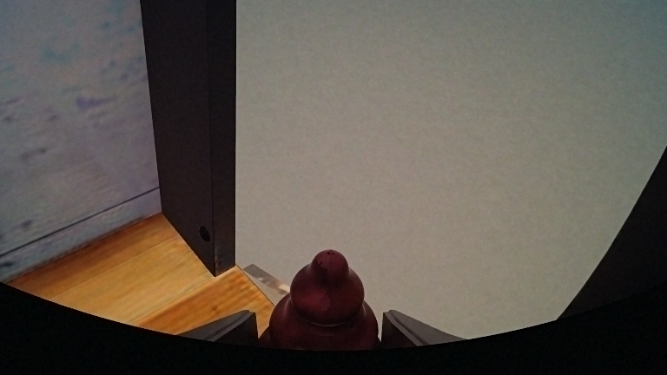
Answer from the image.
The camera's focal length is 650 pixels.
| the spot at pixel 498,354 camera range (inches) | 0.7 |
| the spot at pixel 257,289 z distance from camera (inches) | 10.3 |
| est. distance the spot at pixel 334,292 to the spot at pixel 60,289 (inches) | 6.9 |
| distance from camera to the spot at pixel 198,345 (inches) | 0.7 |
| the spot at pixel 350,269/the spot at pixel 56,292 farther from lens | spot at pixel 56,292 |
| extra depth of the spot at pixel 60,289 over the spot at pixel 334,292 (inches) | 5.4 |
